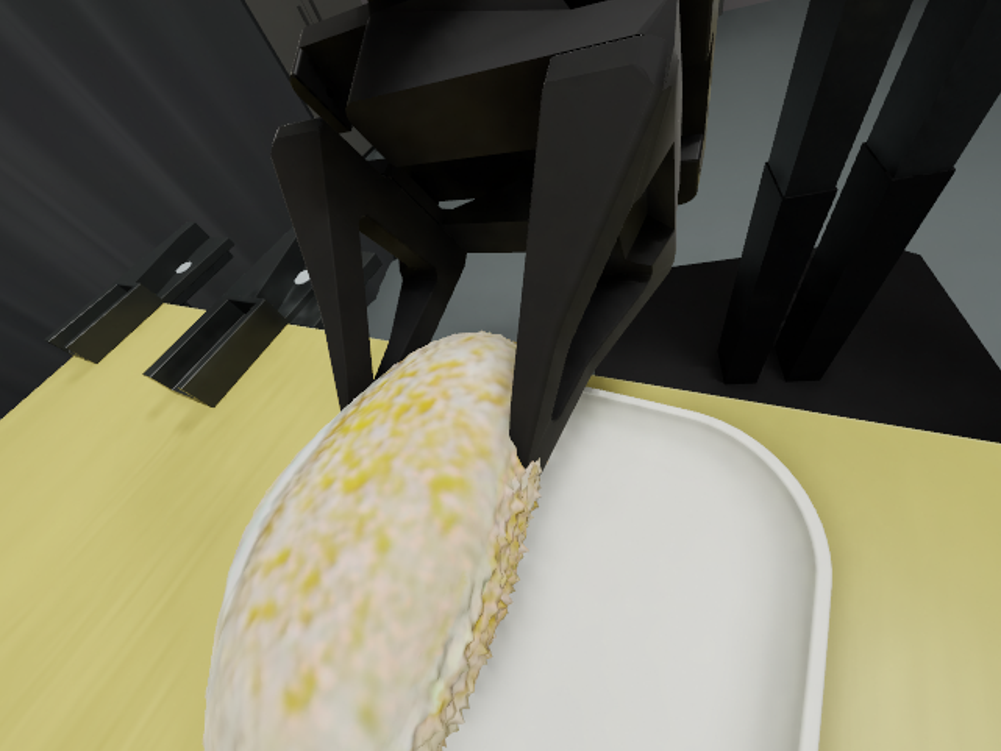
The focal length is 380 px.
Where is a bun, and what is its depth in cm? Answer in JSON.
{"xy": [384, 669], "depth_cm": 6.0}
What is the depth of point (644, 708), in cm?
10.8
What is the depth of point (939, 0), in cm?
32.1
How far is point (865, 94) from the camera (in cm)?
33.3
